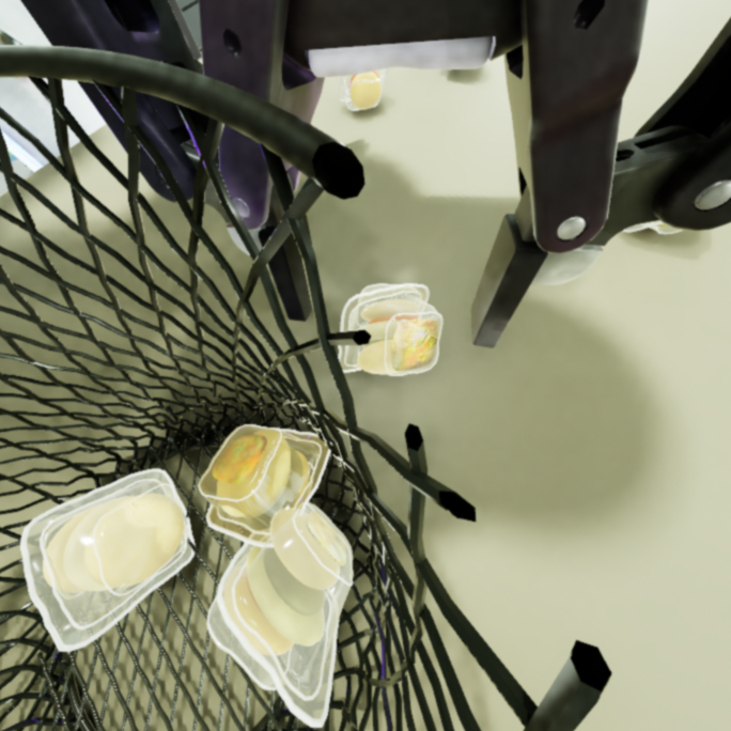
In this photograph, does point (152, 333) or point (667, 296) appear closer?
point (667, 296)

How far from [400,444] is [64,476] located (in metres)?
0.16

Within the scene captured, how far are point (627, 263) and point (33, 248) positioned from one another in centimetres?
39.0

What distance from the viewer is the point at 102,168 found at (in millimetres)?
203

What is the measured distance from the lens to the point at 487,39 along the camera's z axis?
3.5 cm

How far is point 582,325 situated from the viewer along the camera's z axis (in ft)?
0.39

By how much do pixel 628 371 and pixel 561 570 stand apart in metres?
0.09

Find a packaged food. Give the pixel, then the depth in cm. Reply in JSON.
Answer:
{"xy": [312, 569], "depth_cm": 6.7}

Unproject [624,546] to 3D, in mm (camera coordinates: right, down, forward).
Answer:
(90, 63, 93)

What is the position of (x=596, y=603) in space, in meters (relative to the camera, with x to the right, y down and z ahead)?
(0.076, 0.079, 0.090)

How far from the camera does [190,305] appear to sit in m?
0.15

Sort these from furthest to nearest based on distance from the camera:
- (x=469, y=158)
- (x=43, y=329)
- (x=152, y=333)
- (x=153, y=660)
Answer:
(x=469, y=158)
(x=152, y=333)
(x=153, y=660)
(x=43, y=329)

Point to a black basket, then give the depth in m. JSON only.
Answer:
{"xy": [269, 126], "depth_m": 0.015}

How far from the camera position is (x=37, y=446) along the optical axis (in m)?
0.13

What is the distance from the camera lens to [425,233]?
146mm

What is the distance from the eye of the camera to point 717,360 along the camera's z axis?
0.360 ft

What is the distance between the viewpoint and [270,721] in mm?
84

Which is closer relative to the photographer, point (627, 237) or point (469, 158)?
point (627, 237)

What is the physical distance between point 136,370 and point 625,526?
17.9 cm
